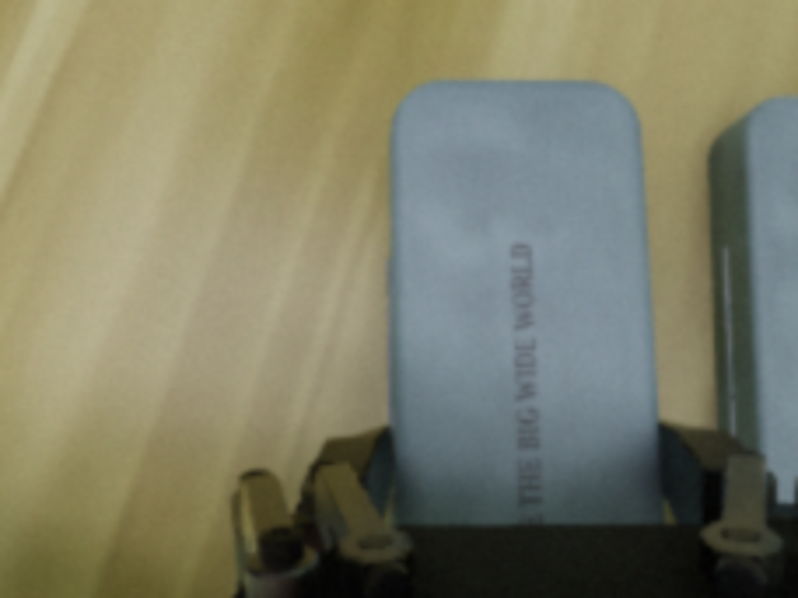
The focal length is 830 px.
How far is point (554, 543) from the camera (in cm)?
13.1
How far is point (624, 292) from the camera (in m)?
0.209
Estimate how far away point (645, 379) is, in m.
0.206
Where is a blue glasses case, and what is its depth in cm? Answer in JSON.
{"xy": [565, 333], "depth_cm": 20.6}
